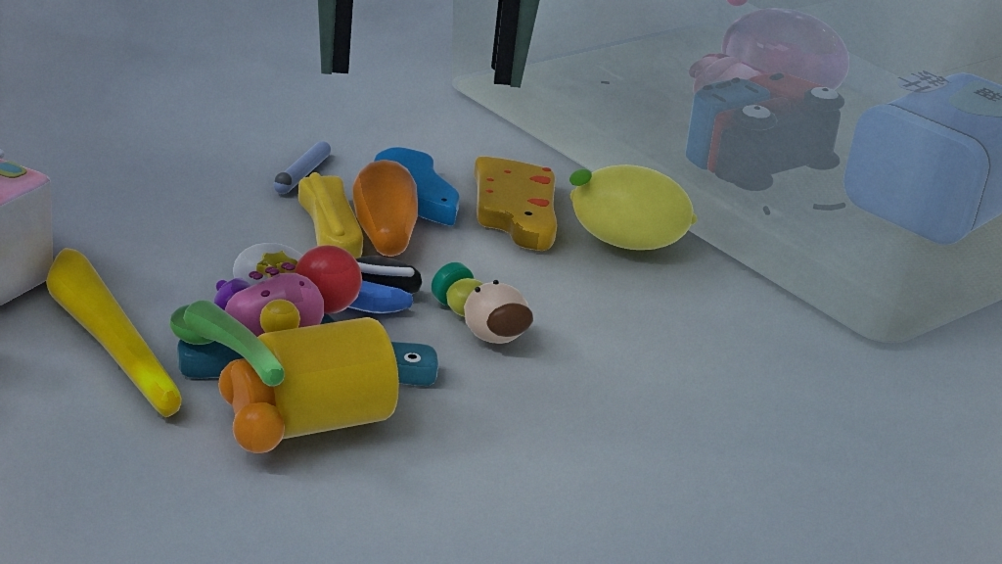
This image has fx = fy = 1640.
**Question:** Can you see whether the orange toy carrot or the green toy spoon is farther from the camera?
**Answer:** The orange toy carrot.

**Question:** What is the longest measurement of the pale yellow round toy at (645,222)?
**Answer:** 5.8cm.

**Question:** Can the hand, opened 7cm, get around the pale yellow round toy at (645,222)?
**Answer:** Yes.

**Question:** I'm wondering how far the long yellow stick at (68,267) is from the green toy spoon at (223,330).
**Answer:** 10.6cm.

